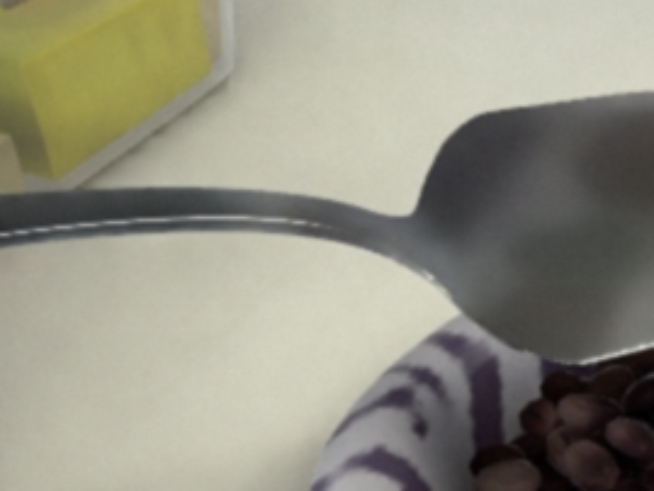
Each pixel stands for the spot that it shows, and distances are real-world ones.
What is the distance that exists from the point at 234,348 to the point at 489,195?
11.7cm

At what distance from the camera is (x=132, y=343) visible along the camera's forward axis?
0.29 meters

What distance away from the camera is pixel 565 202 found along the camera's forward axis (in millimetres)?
179

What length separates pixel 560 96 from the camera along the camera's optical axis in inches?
13.84

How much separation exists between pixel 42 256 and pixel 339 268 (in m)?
0.07

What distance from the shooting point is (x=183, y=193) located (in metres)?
0.16

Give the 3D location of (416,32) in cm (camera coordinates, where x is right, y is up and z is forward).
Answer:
(2.5, 6.1, 39.6)

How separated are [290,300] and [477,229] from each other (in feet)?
0.41

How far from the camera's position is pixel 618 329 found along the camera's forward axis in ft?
0.54

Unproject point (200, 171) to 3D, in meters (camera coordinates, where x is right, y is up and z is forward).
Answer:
(-0.030, 0.018, 0.350)

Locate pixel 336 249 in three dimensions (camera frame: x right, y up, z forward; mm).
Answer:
(2, -1, 311)

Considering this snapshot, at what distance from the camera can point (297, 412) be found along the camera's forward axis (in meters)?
0.27

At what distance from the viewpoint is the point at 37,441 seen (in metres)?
0.28

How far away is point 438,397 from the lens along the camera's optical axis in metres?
0.22

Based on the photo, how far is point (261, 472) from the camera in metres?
0.26
